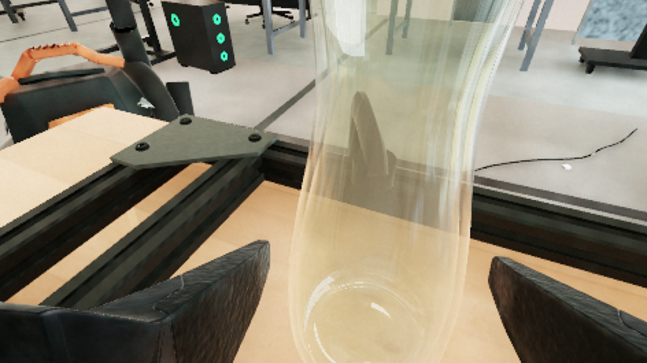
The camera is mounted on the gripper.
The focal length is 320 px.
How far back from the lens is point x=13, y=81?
0.697 m.
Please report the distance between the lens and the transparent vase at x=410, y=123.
0.049 m.
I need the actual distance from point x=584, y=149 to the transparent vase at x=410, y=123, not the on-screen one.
2.042 m.
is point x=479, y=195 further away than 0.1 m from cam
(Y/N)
Y.
